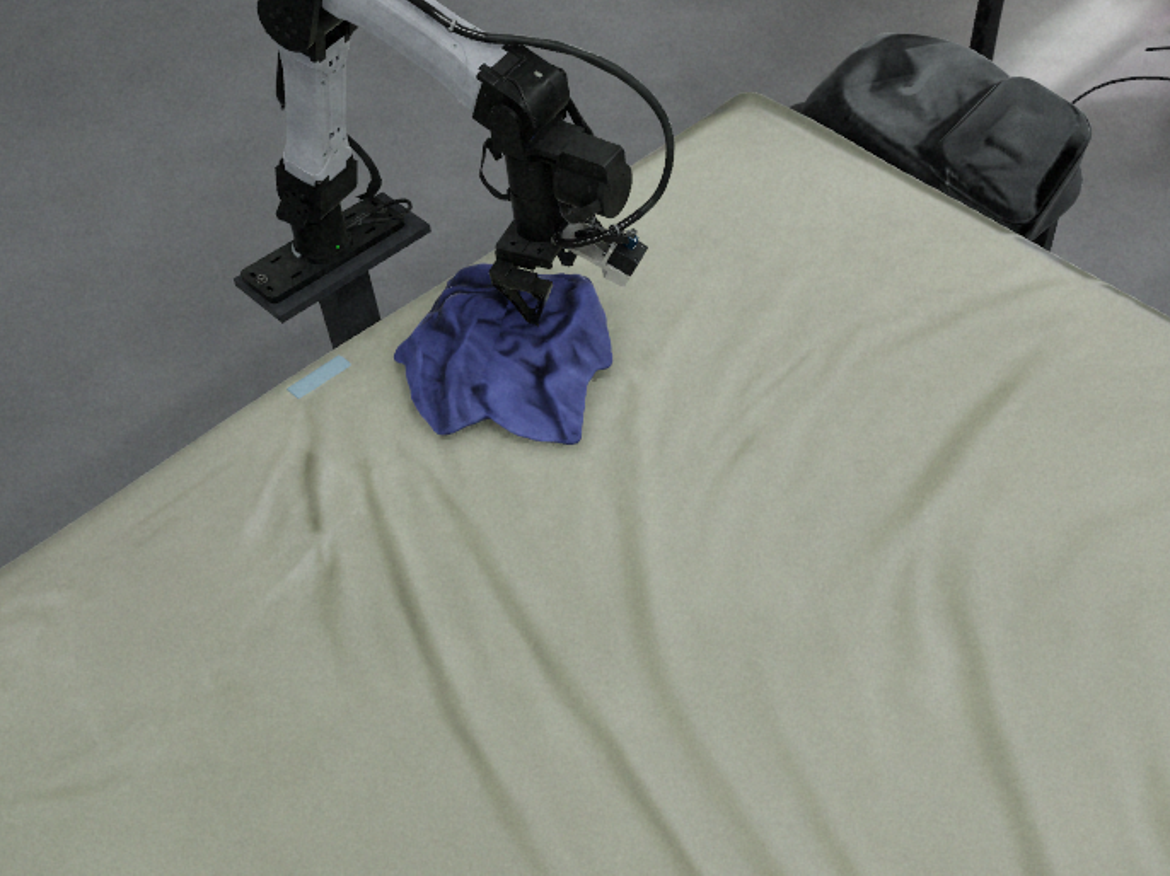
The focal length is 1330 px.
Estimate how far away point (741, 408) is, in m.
1.494
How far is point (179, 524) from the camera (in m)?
1.372
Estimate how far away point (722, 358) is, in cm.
154.6
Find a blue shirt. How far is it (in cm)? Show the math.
Location: (449, 365)
Edge pixels: (401, 343), (611, 360)
Size in pixels = √((611 - 401)² + (360 - 343)²) = 211 px
Physical size ≈ 23.8 cm
Depth = focal length · physical size / size in pixels = 1330 · 23.8 / 211 = 150.0 cm
